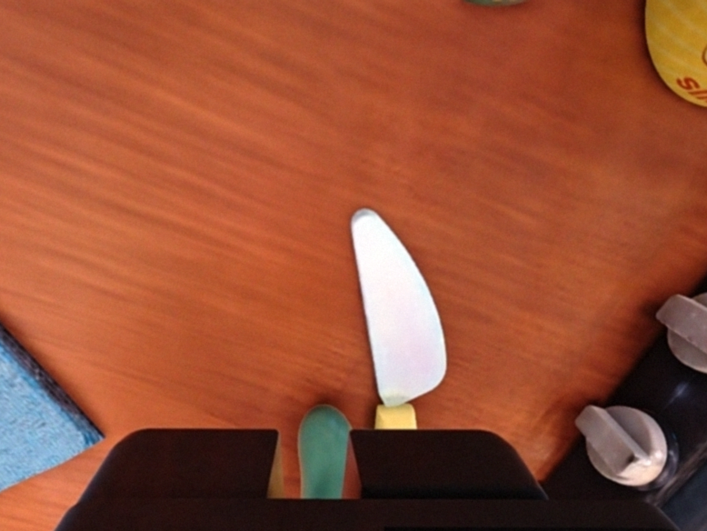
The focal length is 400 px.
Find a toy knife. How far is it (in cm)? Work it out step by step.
Location: (403, 301)
Opposite edges: (366, 321), (437, 312)
Span in pixels = √((437 − 366)² + (321 − 312)²) = 72 px
Real span ≈ 2.5 cm
Depth = focal length × real span / span in pixels = 400 × 2.5 / 72 = 13.9 cm
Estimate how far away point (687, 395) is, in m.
0.14
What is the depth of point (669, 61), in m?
0.11
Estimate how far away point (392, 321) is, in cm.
14.4
